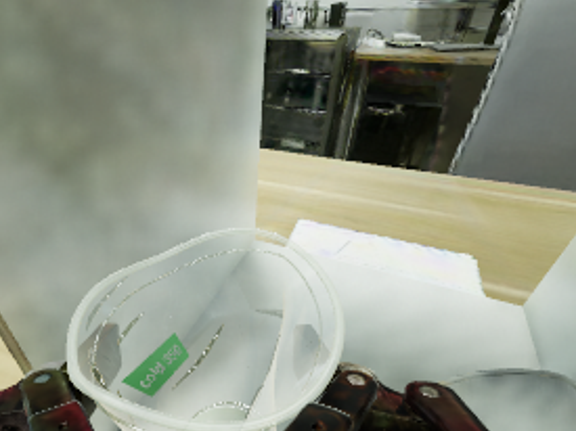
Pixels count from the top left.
Q1. How distant is the clear cup at pixel column 107, row 363 from the spot at pixel column 82, row 268?
[A] 0.030 metres
[B] 0.142 metres
[C] 0.066 metres
A1. [C] 0.066 metres

Q2. Between the clear cup at pixel column 107, row 363 and the spot at pixel column 369, row 337, which is further from where the shot was taken?
[A] the spot at pixel column 369, row 337
[B] the clear cup at pixel column 107, row 363
A2. [A] the spot at pixel column 369, row 337

Q3. I'm wondering how far the spot at pixel column 97, row 105 is from the spot at pixel column 239, row 176.
[A] 0.193 metres
[B] 0.376 metres
A3. [A] 0.193 metres

Q4. What is the direct line distance between the spot at pixel column 61, row 250 and the spot at pixel column 340, row 419?
[A] 0.292 metres
[B] 0.135 metres
A4. [B] 0.135 metres

Q5. For this image, is the camera closer to the spot at pixel column 61, row 250 or not, when compared with the spot at pixel column 239, row 176?
[A] Yes
[B] No
A5. [A] Yes

Q6. Say the depth of the spot at pixel column 340, row 419.
[A] 0.053 metres
[B] 0.078 metres
A6. [B] 0.078 metres

Q7. What's the distance to the spot at pixel column 91, row 189 from the camera position?
[A] 0.151 metres
[B] 0.070 metres
A7. [A] 0.151 metres

Q8. How far back from the lens is the spot at pixel column 97, row 105?
[A] 0.242 metres
[B] 0.147 metres
A8. [B] 0.147 metres

